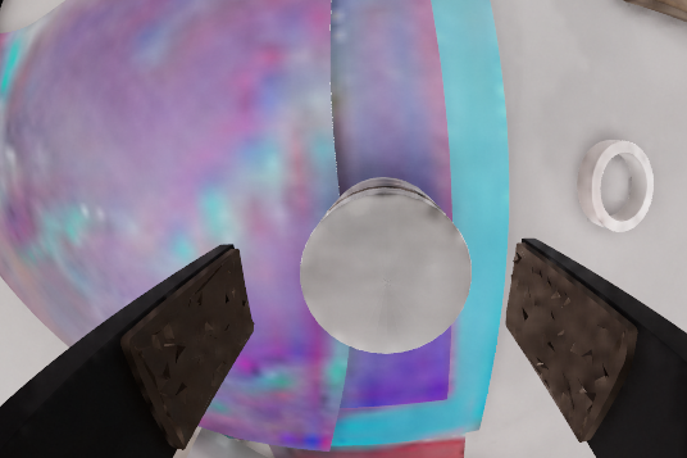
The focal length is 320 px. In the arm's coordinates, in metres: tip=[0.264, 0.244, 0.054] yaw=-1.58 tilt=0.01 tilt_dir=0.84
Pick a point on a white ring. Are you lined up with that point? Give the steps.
White ring: pixel (590, 194)
Going straight down, the gripper lands at: (378, 278)
Offset right in the picture ≈ 0.100 m
Offset up in the picture ≈ 0.019 m
Picture right, in the arm's axes = (cos(yaw), sin(yaw)) = (cos(-1.58), sin(-1.58)) = (-0.009, -1.000)
Picture up, in the arm's axes = (-sin(yaw), cos(yaw)) = (1.000, -0.009)
Move = offset right · picture right + offset up · picture up = 0.100 · (-0.009, -1.000) + 0.019 · (1.000, -0.009) = (0.018, -0.100) m
Target = tip + move = (0.264, 0.244) + (0.018, -0.100) = (0.282, 0.144) m
Distance to move = √(0.018² + (-0.100)²) = 0.102 m
Lined up (within 0.02 m)? 0.102 ≥ 0.02, so no
